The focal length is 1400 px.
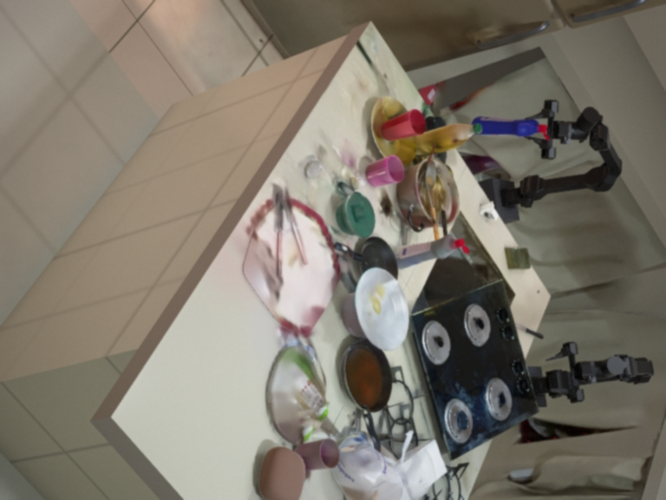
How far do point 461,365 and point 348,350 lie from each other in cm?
53.2

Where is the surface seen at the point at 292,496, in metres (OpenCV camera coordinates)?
(-0.105, 0.640, 3.643)

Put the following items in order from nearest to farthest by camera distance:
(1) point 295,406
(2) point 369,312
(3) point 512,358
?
(1) point 295,406 < (2) point 369,312 < (3) point 512,358

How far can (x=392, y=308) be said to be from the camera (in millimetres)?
4115

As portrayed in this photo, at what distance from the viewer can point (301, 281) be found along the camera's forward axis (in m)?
3.957

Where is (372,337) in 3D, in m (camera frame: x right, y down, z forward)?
(0.113, 0.249, 3.997)

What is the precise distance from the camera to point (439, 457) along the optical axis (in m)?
4.098

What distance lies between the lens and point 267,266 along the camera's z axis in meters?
3.861

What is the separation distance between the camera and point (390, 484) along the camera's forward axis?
386.6 cm

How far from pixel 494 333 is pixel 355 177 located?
2.456ft

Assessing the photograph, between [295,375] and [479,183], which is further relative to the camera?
[479,183]

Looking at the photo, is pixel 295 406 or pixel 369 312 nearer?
pixel 295 406

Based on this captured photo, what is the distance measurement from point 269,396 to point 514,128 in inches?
49.79

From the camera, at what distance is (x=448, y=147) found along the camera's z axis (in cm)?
442.9

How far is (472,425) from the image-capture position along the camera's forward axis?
14.244 feet

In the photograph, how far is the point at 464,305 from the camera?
4.465 meters

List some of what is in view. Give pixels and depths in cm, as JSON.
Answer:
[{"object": "large frying pan", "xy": [372, 391], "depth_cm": 408.2}, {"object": "blue cleaner bottle", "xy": [528, 130], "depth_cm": 440.0}, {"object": "black glass stove", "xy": [478, 351], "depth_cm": 446.9}, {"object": "white plate", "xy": [385, 333], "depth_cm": 406.5}]

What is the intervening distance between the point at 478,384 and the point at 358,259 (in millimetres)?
628
